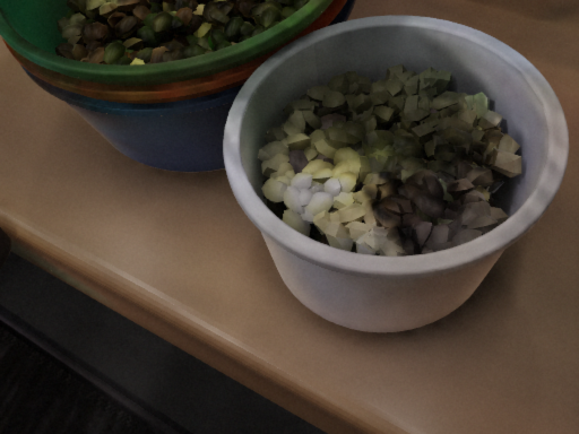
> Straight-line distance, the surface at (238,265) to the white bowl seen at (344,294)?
I'd say 56mm.
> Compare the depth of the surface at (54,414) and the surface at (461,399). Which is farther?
The surface at (54,414) is farther.
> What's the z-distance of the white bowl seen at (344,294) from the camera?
Depth: 147mm.
